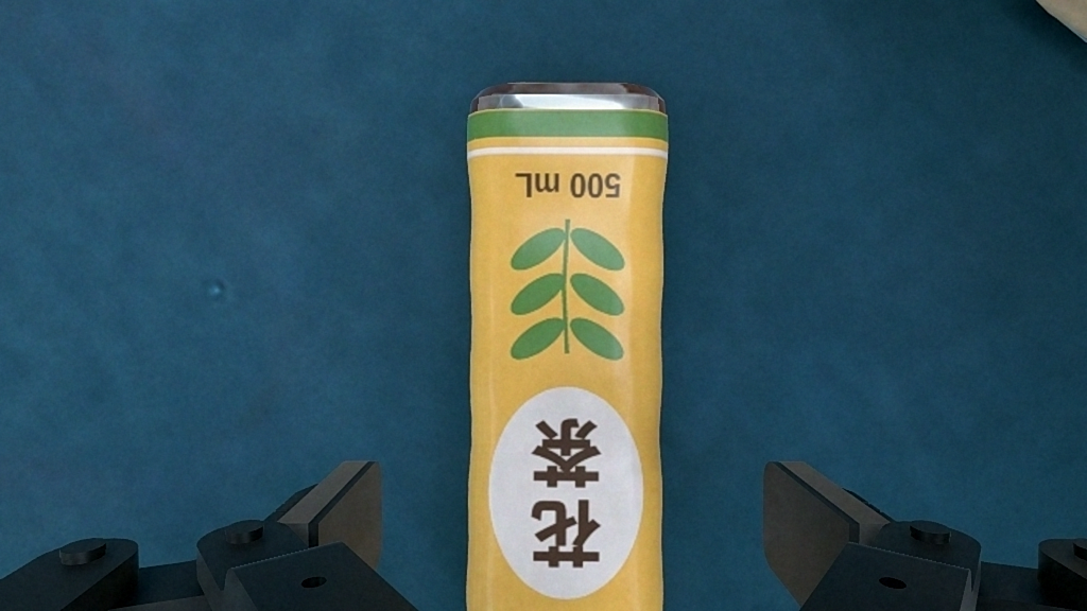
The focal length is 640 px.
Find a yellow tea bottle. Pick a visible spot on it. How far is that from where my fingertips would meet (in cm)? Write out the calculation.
Where the fingertips would meet: at (571, 500), depth ≈ 13.9 cm
Yellow tea bottle: at (557, 243), depth ≈ 17.1 cm
Forward = object depth - fingertip depth = 17.1 - 13.9 = 3.2 cm
Right of the fingertips ≈ -0.2 cm
Down from the fingertips ≈ -5.9 cm
Straight-line distance = sqrt(forward^2 + right^2 + down^2) = sqrt(3.2^2 + (-0.2)^2 + (-5.9)^2) = 6.7 cm
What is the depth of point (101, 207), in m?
0.227
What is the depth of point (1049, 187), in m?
0.225
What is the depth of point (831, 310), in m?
0.228
